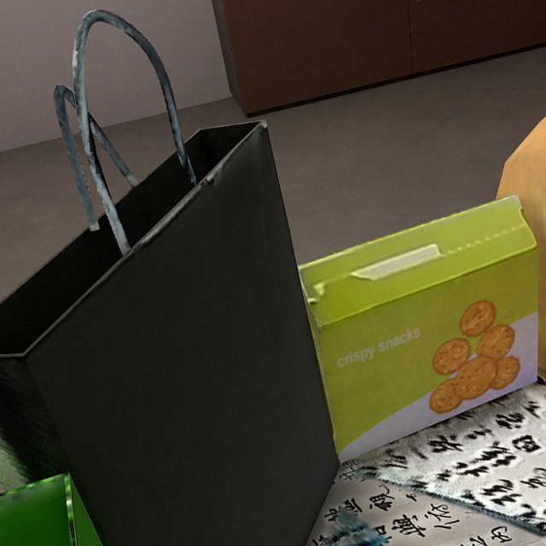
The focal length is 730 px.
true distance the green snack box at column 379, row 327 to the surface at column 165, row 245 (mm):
261
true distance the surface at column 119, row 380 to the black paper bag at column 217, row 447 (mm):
113
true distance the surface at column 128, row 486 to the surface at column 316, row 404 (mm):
246
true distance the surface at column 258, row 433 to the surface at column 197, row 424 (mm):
82
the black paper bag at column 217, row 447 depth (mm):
459
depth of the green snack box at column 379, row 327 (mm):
605
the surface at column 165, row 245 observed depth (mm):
398
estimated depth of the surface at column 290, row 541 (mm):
569
